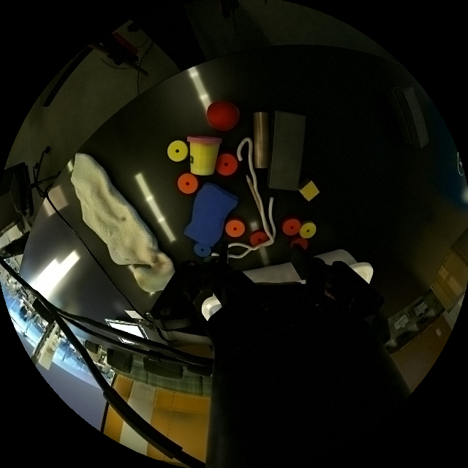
Prompt: Looking at the image, how far left or right of the fingertips is the orange disc at (185, 178)?
Response: That's 0.110 m left.

Prompt: How big is the sideways gap from the hand to the blue sponge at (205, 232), and which way?
Response: Probably 0.079 m left.

Prompt: Tell me whether the orange disc at (185, 178) is above or below the gripper axis in the wrist view, and how far.
Response: 0.072 m up in the wrist view.

Prompt: Tell me how far the end effector's fingertips are from the point at (300, 65).
Response: About 0.313 m from the point at (300, 65).

Prompt: How far the fingers are from the white towel at (104, 210)?
Response: I'd put it at 0.314 m.

Prompt: Compute the depth of the gray block at (289, 158) in camera coordinates.
Response: I'd say 0.224 m.

